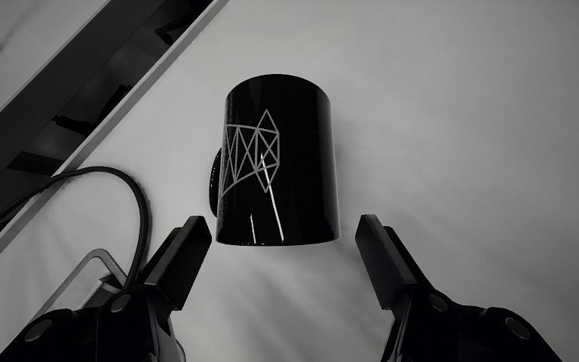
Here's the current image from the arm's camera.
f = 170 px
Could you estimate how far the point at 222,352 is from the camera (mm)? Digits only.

149

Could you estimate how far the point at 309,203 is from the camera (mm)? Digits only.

90

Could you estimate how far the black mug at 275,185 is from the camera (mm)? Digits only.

87

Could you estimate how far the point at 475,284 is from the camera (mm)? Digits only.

134

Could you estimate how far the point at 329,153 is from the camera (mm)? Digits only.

108

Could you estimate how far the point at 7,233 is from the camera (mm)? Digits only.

199

